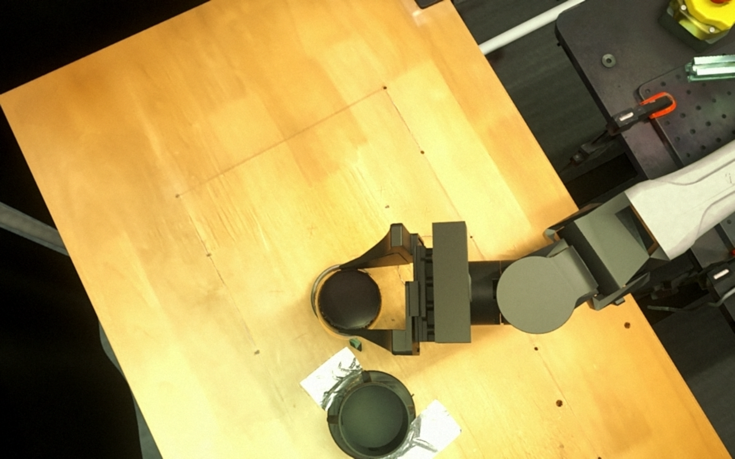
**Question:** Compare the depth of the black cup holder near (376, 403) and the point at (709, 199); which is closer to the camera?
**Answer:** The point at (709, 199).

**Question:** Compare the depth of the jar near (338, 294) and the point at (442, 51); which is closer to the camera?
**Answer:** The jar near (338, 294).

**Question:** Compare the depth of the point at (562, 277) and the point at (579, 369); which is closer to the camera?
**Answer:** The point at (562, 277).

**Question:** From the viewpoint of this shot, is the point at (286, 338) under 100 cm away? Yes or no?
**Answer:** Yes.

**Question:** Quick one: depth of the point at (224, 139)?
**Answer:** 83.4 cm.

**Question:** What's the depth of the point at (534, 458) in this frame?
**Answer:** 76.5 cm.

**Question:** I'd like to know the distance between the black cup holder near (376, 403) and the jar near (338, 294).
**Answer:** 19.5 cm.

